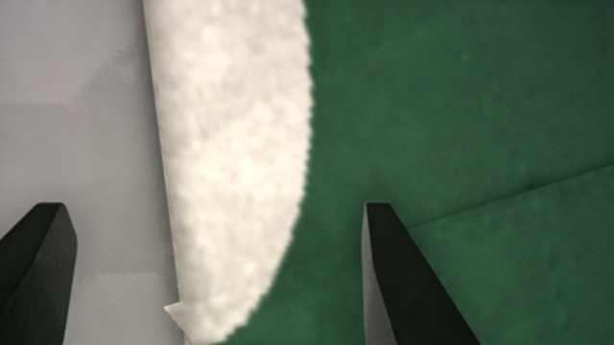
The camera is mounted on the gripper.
Relative to the camera, the surface at [68, 208] sits at a depth of one hundred thirty-nine millimetres.
Looking through the camera, the surface at [133, 279] is about one hundred forty-four millimetres away.
Judging by eye, the surface at [32, 56] is one hundred thirty-one millimetres from the camera.
The direct distance between the surface at [68, 208] and the surface at [249, 18] works out to fifty-four millimetres.
Along the camera's viewing axis, the surface at [460, 48] is one hundred twenty millimetres out.
The range from the camera to the surface at [245, 204] is one hundred twenty-five millimetres.
